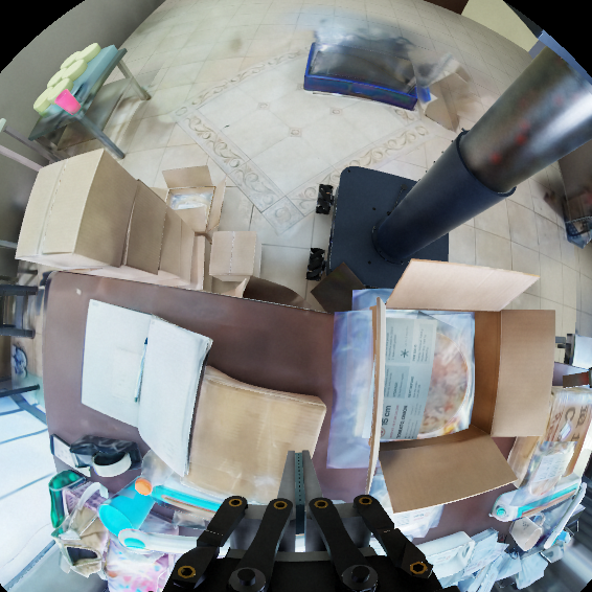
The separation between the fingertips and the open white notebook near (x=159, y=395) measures 0.34m.
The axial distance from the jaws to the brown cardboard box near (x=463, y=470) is 0.06m.
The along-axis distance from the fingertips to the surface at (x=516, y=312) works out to 0.09m.
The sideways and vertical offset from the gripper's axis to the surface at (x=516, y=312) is 0.28m right and 0.11m up.
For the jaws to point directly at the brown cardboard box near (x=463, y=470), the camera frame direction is down.
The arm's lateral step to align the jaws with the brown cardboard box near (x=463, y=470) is 0.19m right.
